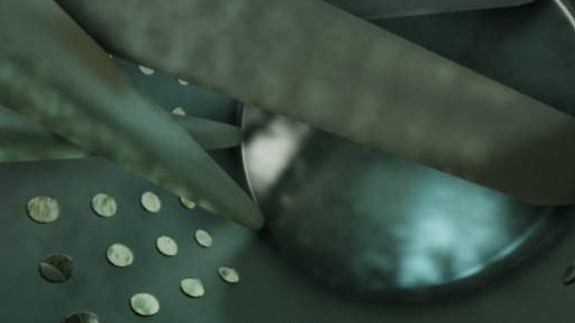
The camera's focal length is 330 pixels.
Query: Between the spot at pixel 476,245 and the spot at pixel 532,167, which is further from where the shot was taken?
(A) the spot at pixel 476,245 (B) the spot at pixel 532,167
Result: A
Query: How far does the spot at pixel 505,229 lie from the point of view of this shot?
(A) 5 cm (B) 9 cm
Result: B
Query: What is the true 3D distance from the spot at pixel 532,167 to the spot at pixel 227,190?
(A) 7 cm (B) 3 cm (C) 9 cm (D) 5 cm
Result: A
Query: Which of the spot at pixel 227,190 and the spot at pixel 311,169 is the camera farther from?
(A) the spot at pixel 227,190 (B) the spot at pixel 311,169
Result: B
